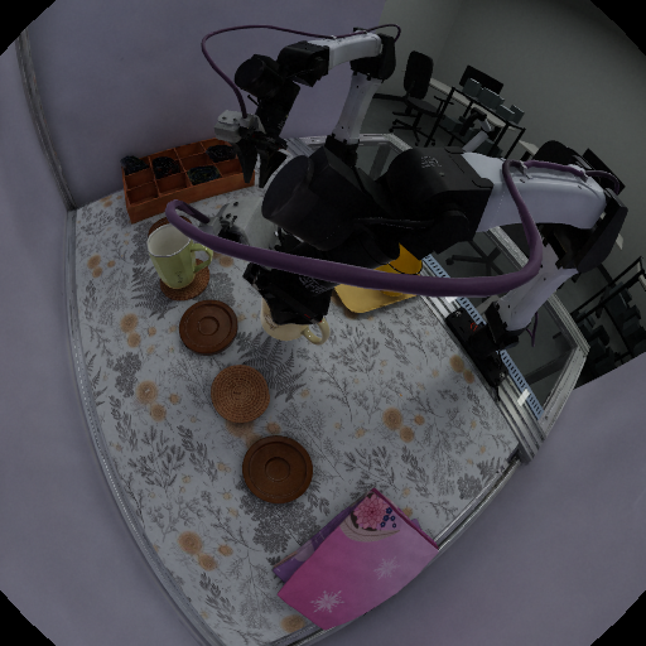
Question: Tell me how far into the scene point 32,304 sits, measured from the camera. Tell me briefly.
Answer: 12 in from the camera.

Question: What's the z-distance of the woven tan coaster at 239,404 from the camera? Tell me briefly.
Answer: About 17 in from the camera.

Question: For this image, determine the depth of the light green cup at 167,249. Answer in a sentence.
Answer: It's roughly 19 in from the lens.

